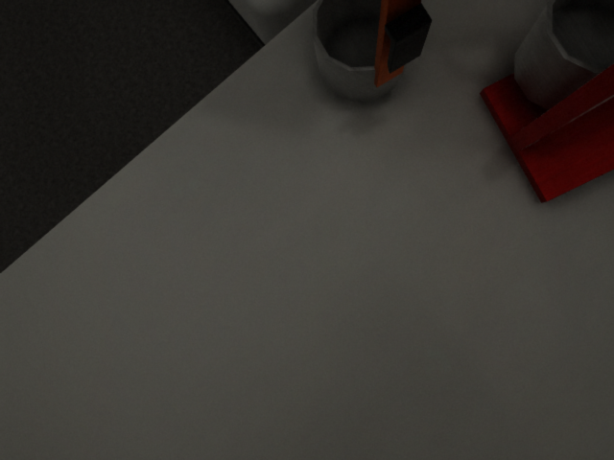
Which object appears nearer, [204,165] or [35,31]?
[204,165]

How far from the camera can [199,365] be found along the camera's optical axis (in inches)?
8.46

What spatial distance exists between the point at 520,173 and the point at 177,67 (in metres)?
1.01

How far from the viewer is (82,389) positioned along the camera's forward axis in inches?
8.75

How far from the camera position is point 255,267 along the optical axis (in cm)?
21.3

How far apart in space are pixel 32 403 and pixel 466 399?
0.785 feet

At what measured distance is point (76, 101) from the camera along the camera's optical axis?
3.441 ft

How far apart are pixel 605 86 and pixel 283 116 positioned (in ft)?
0.47

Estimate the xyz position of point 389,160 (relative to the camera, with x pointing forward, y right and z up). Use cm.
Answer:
(20.7, 4.4, 3.7)

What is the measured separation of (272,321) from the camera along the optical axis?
0.21 metres

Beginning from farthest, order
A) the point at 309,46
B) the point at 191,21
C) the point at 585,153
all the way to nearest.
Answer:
the point at 191,21 → the point at 309,46 → the point at 585,153

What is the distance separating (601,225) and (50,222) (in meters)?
1.18

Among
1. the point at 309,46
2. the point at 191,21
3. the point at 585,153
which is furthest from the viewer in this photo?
the point at 191,21

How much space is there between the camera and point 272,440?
0.21 meters

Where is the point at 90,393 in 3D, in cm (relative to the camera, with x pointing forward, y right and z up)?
(22.2, -12.2, -9.2)

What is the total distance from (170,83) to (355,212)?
0.97 meters

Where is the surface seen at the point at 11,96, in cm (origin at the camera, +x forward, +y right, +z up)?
(107.3, -80.6, 36.4)

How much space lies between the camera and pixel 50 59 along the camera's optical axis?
3.491ft

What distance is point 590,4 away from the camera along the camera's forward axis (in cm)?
17.5

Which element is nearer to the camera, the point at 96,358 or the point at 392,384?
the point at 392,384

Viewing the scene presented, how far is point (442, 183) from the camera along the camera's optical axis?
8.01 inches

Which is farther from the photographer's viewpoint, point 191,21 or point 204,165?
point 191,21

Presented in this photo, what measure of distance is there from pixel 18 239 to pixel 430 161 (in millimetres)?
1188
